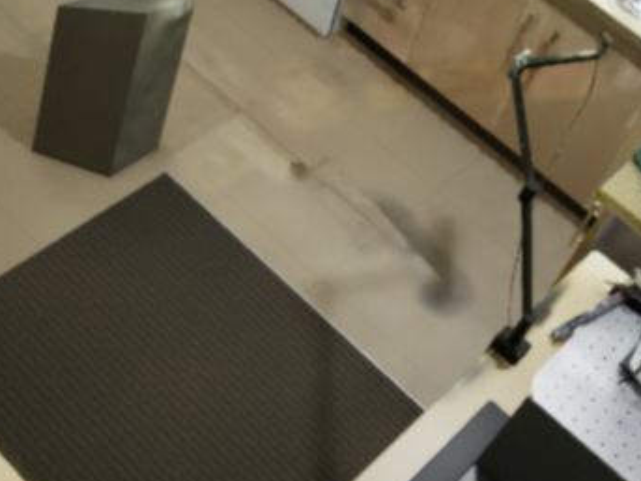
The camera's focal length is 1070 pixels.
distance from the grey bin at <144, 51> to the cabinet door at <483, 14>: 1.15 m.
depth to the cabinet door at <483, 14>: 3.59 m.
estimated depth of the grey bin at <144, 51>: 3.21 m.
larger camera distance the spot at <191, 461> or the spot at <335, 277>: The spot at <335, 277>.
the spot at <249, 343> distance to camera: 3.30 m.
the spot at <541, 272> vs the spot at <527, 345> nearer camera: The spot at <527, 345>.
straight-line distance the spot at <331, 270> to the spot at <541, 272>: 0.74 m.
the spot at <331, 270> depth estimate: 3.52 m.
